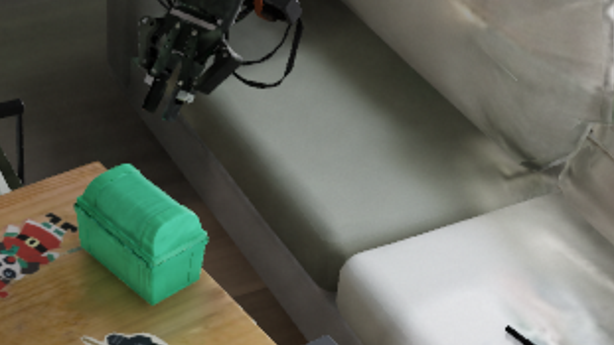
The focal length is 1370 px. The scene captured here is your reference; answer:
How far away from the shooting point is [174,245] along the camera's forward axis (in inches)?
57.80

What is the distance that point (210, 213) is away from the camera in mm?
3142

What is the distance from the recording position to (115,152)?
10.813 feet

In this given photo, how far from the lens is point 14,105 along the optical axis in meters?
1.93

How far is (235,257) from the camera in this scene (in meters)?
3.03

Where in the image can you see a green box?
[123, 196]

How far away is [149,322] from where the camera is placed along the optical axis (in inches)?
57.99

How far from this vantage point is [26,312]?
4.813ft

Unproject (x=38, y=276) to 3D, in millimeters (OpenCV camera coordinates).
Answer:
(-297, 116, 1513)

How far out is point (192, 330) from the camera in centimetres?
147.0

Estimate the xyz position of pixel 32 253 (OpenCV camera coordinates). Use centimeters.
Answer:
(-31.0, 9.2, 154.2)
